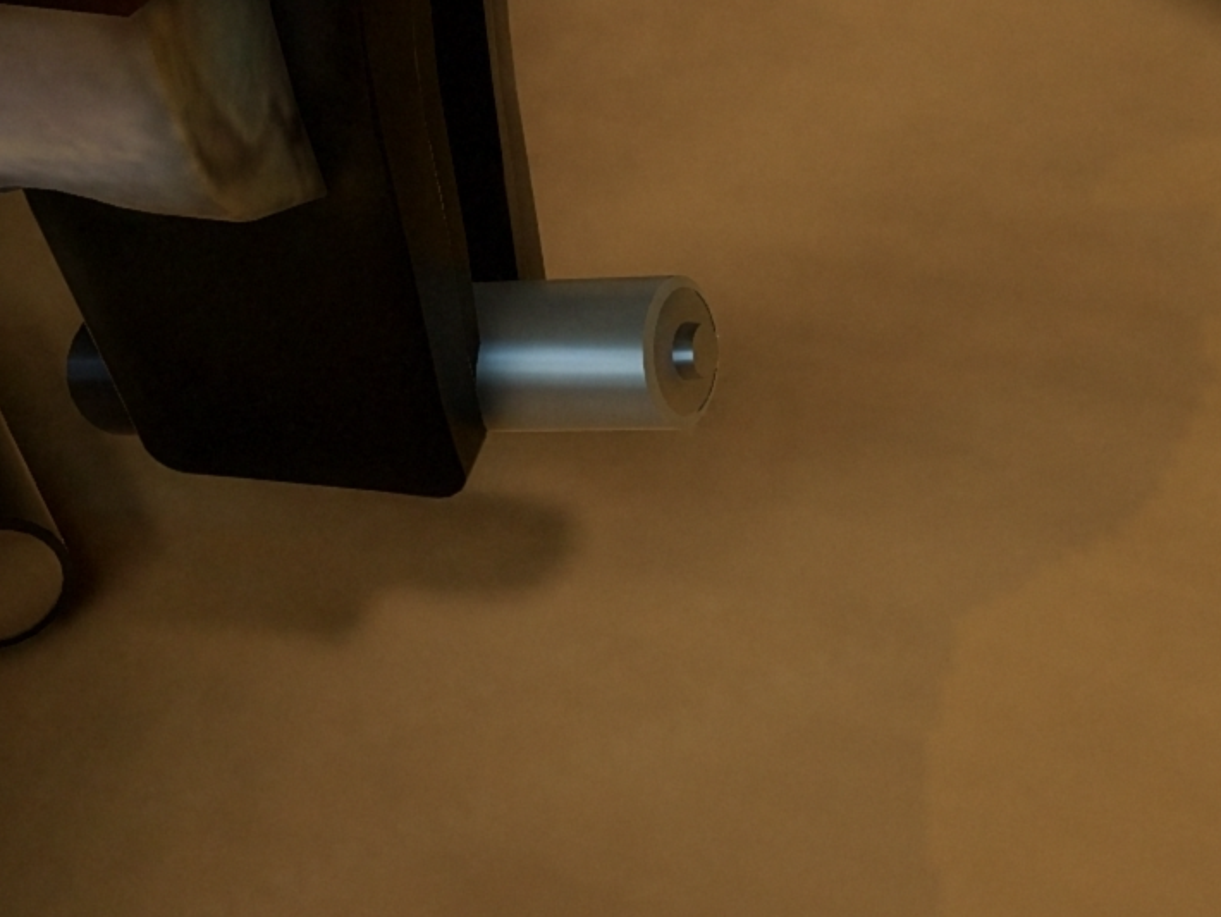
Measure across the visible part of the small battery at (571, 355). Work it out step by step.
Actual size ≈ 1.6 cm
Opposite edges: (478, 359), (718, 350)
Apparent size = sqrt((718 - 478)^2 + (359 - 350)^2) = 240 px
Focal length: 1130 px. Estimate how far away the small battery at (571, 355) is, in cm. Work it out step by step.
Distance from the camera = focal length * actual size / apparent size = 1130 * 1.6 / 240 = 7.5 cm
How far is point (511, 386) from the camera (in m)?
0.07
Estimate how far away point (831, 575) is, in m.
0.09
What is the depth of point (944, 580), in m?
0.09
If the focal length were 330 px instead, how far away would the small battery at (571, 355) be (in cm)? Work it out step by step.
Distance from the camera = focal length * actual size / apparent size = 330 * 1.6 / 240 = 2.2 cm
